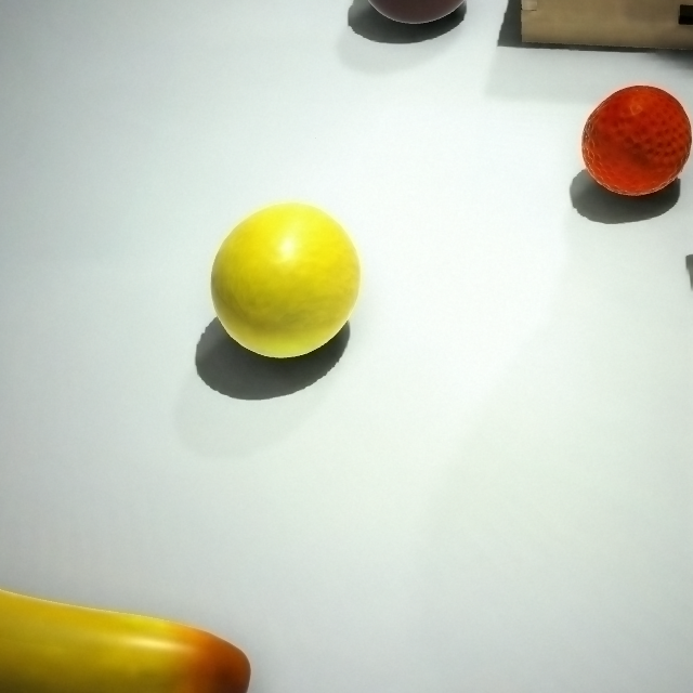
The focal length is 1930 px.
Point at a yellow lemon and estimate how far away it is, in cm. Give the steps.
Location: (308, 264)
Edges: (230, 335), (340, 225)
Size in the image = √((340 - 230)² + (335 - 225)²) = 156 px
Actual size ≈ 5.7 cm
Distance from the camera = focal length · actual size / size in the image = 1930 · 5.7 / 156 = 70.5 cm
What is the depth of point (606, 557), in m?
0.632
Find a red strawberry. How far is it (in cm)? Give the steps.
Location: (649, 118)
Edges: (636, 85), (636, 194)
Size in the image = 194 - 85 = 109 px
Actual size ≈ 4.3 cm
Distance from the camera = focal length · actual size / size in the image = 1930 · 4.3 / 109 = 76.1 cm
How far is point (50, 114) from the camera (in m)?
0.859
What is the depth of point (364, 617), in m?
0.620
